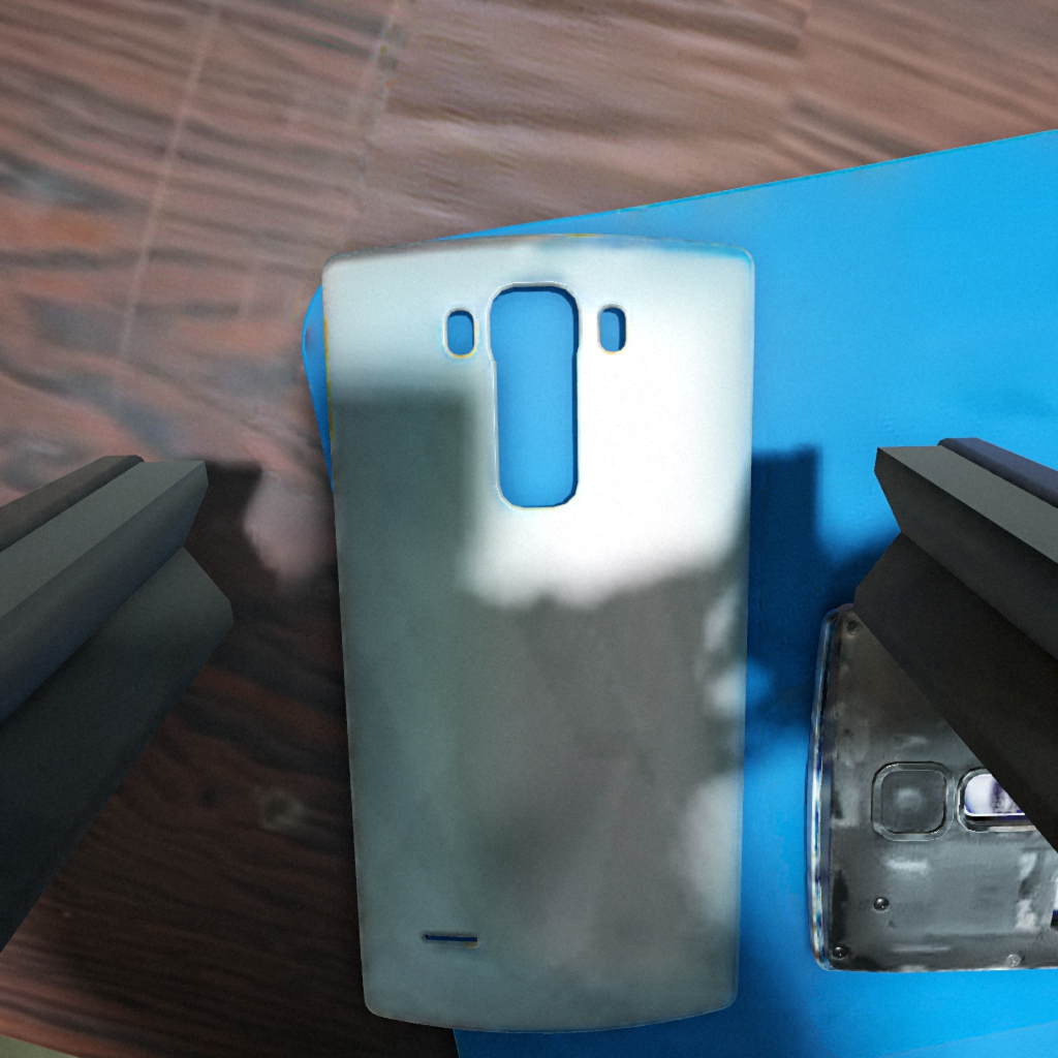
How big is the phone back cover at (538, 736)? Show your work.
Physical span ~ 14.0 cm
Edge pixels: (538, 233), (538, 1033)
Span in the image = 1033 - 233 = 800 px
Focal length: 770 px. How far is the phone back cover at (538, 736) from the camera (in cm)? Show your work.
Depth = focal length * physical span / span in the image = 770 * 14.0 / 800 = 13.5 cm
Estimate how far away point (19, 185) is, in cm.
12.6
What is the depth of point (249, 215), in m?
0.127
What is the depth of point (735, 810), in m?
0.138
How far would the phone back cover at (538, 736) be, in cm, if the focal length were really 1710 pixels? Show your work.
Depth = focal length * physical span / span in the image = 1710 * 14.0 / 800 = 29.9 cm
